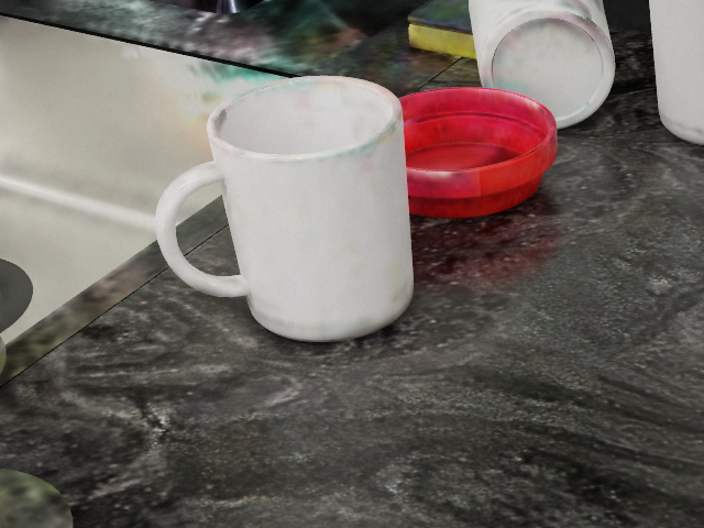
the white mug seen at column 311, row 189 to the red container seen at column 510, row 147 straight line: 7.9 in
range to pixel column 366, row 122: 29.6 in
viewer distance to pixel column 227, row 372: 28.8 in
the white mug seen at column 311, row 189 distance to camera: 27.4 in
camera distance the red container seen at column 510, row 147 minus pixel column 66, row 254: -9.5 in
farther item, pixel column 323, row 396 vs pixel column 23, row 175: pixel column 23, row 175
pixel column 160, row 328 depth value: 30.1 in
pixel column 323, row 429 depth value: 27.1 in
